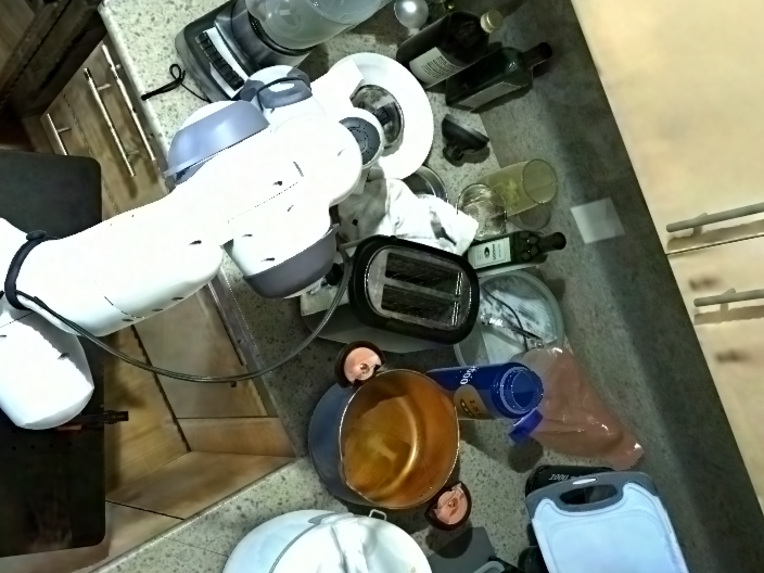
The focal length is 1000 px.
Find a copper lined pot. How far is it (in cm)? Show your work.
Pixel: (390, 453)
Endpoints: (318, 404), (455, 462)
Size in pixels = sqrt((455 - 318)^2 + (462 - 404)^2) = 149 px
Physical size ≈ 24.8 cm
Distance from the camera = focal length * physical size / size in pixels = 1000 * 24.8 / 149 = 166.4 cm
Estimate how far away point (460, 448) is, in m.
1.82
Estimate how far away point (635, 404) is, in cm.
190.9
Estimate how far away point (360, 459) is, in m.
1.70
